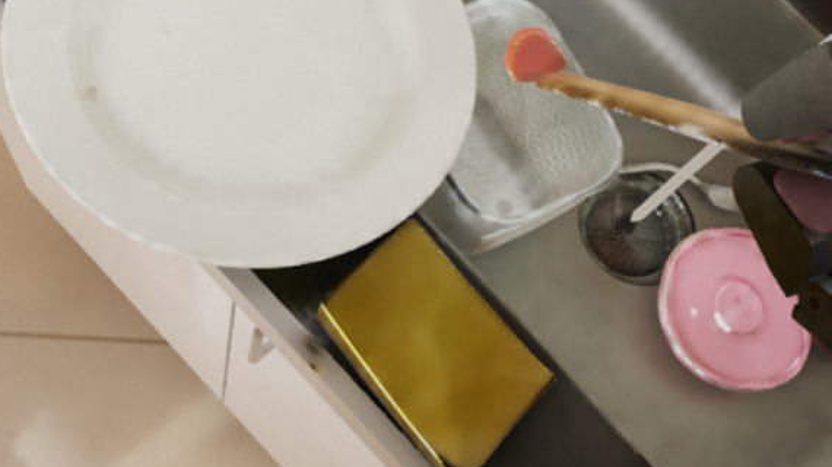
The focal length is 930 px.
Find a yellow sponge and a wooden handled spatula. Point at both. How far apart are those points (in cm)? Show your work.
Yellow sponge: at (428, 384), depth ~ 48.1 cm
Wooden handled spatula: at (536, 45), depth ~ 50.5 cm
Offset across the image ~ 19.0 cm
Depth offset = 50.5 - 48.1 = 2.4 cm
Distance = sqrt(offset across the image**2 + depth offset**2) = sqrt(19.0**2 + 2.4**2) = 19.2 cm
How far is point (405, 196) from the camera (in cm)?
49.4
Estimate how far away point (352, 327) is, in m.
0.48
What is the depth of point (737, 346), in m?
0.63
